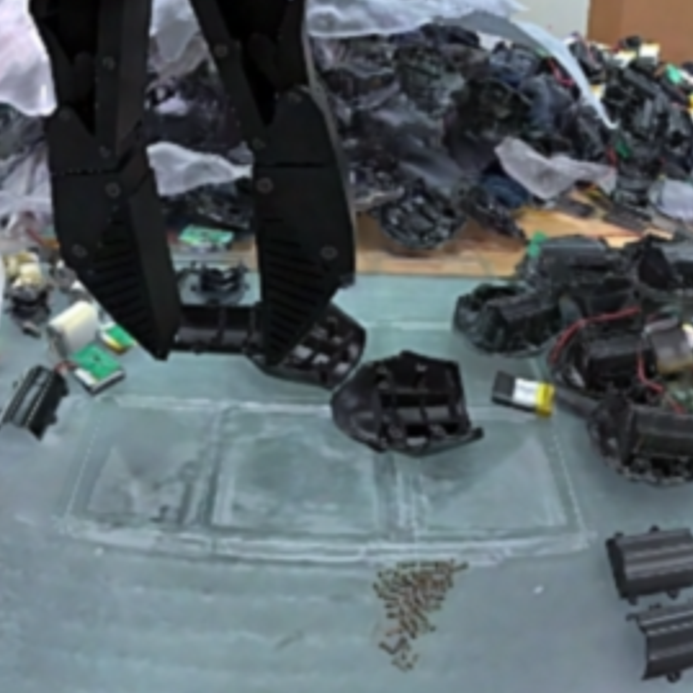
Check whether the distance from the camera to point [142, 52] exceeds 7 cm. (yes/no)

Yes.

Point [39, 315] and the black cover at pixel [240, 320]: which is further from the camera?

Point [39, 315].

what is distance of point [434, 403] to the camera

About 24.5 cm.

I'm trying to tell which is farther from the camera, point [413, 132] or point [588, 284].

Point [413, 132].

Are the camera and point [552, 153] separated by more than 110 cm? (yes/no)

No.

